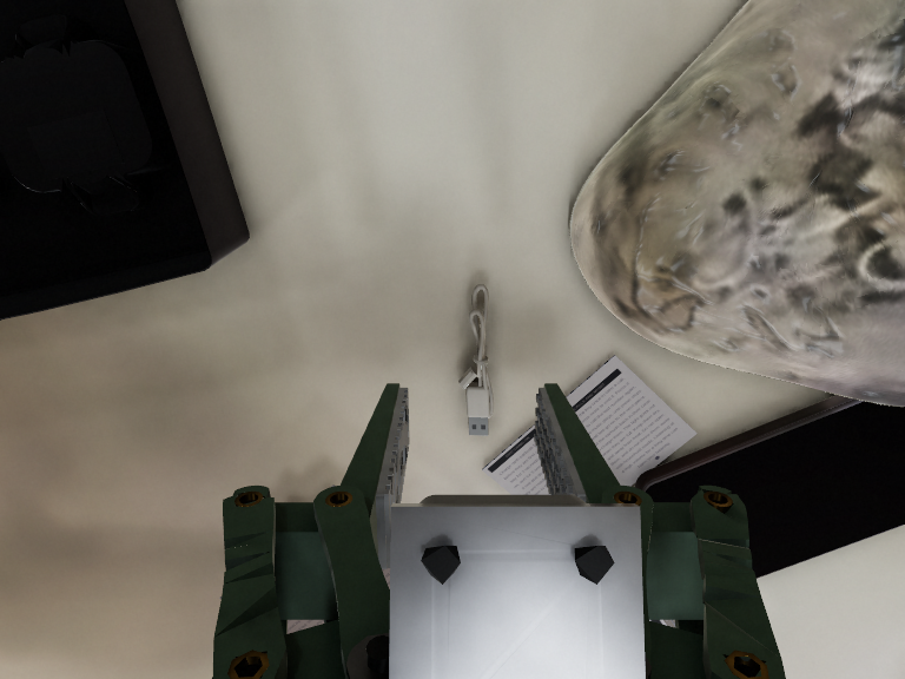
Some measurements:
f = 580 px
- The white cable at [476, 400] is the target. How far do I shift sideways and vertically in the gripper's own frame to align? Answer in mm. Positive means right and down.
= 4, 19
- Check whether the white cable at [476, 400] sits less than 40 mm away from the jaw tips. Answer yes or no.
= No.
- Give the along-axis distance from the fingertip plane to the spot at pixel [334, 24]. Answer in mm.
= 63
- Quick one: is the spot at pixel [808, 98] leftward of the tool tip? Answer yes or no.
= No.
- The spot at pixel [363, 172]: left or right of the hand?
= left
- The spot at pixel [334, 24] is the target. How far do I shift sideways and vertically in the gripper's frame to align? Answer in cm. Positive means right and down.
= -5.2, -13.5
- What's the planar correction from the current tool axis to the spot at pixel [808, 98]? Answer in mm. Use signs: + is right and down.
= 118, -106
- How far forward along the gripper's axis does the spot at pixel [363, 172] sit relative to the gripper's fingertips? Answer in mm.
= 63
